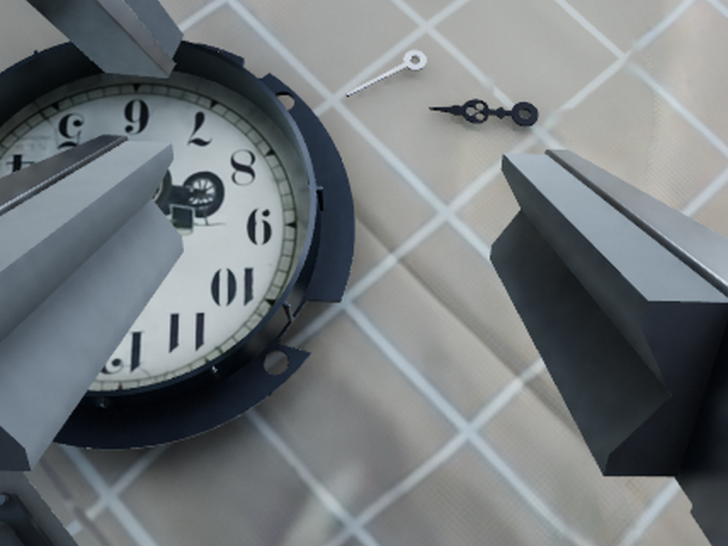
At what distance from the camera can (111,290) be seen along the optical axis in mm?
86

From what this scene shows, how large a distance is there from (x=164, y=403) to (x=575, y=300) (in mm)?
118

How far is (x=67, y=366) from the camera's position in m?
0.070

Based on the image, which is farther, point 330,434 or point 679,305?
point 330,434

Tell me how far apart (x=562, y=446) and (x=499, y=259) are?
95 mm

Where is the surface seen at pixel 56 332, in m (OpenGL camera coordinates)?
(-0.034, -0.007, -0.072)

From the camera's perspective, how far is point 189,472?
0.576 feet

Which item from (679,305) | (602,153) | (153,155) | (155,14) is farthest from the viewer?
(602,153)

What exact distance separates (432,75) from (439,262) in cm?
6.7

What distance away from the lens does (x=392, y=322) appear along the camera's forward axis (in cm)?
19.3

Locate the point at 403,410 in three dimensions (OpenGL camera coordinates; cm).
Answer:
(1.2, -4.1, -18.3)

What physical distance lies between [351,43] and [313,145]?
0.054 meters

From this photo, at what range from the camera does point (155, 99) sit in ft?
0.639

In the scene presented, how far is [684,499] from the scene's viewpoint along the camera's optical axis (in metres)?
0.177

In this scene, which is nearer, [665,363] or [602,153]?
[665,363]

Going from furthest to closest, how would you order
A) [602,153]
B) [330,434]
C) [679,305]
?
1. [602,153]
2. [330,434]
3. [679,305]

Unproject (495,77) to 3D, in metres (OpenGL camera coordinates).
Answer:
(0.045, 0.066, -0.223)

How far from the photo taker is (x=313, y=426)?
0.181 metres

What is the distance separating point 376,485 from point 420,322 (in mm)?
50

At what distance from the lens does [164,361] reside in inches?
6.61

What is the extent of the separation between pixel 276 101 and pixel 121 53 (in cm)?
4.2

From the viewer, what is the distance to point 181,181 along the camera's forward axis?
18.6cm
